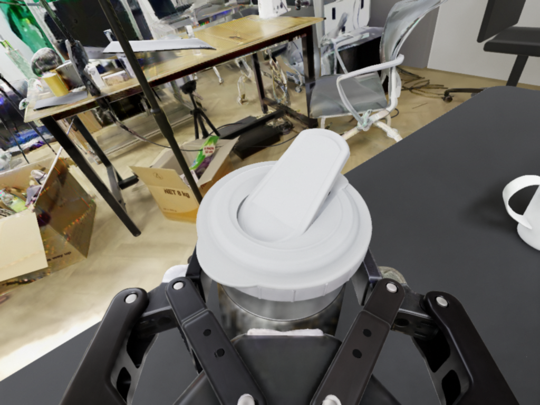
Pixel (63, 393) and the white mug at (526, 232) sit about 0.65 m from each other.
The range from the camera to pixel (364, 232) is 0.12 m.
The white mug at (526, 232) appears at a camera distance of 0.37 m.
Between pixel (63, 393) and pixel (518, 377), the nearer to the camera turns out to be pixel (518, 377).
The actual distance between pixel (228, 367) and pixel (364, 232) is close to 0.08 m.
